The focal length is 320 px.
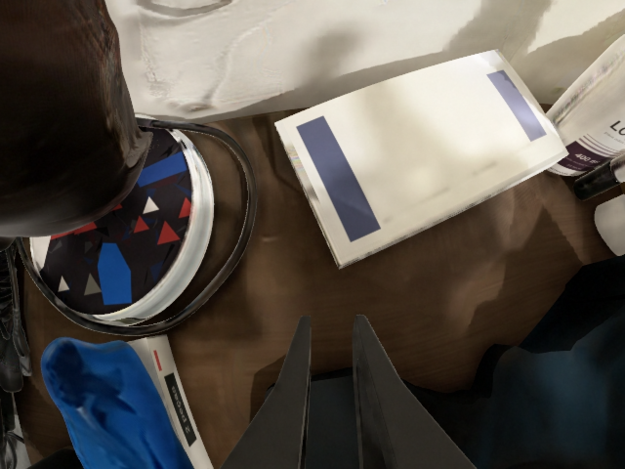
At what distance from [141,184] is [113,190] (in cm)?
5.4

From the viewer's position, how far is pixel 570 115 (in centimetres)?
15.4

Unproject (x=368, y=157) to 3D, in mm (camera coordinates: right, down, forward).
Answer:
(32, -43, 178)

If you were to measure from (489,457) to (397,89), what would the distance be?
229 millimetres

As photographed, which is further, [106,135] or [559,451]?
[559,451]

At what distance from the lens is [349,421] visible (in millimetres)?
150

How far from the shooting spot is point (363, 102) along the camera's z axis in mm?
185

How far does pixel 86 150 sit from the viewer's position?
0.091m

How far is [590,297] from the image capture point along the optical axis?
16.4 cm

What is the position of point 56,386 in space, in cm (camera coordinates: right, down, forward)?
(-12.9, 7.7, 11.4)

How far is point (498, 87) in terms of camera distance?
0.591ft

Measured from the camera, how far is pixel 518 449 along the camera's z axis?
0.134 m

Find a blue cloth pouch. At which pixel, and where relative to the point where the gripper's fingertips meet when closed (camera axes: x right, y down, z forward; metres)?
(107, 432), offset (-0.111, 0.069, 0.008)

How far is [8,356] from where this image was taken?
0.156m

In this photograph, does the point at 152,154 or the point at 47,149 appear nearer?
the point at 47,149

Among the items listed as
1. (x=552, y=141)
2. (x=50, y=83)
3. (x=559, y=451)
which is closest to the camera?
(x=50, y=83)

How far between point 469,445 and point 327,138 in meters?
0.196

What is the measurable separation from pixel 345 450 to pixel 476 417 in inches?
3.01
